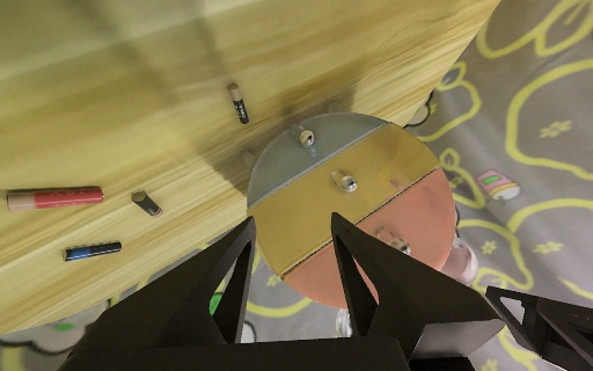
Operator: Estimate the distance from the camera to the red battery at (68,196).
Robot: 15.7 cm
Operator: how much farther is the point at (121,0) compared to the point at (101,336)
Robot: 6.0 cm
Operator: Where along the depth axis is the point at (327,274), counting from the camera?
Robot: 17.4 cm
Operator: Is the point at (401,363) more in the foreground than the point at (220,307)?
Robot: yes
Operator: camera distance: the point at (242,311) less than the point at (258,63)?
Robot: yes
Operator: Can you estimate how far the red battery at (68,196) is from the point at (101,336)?
Robot: 20.1 cm
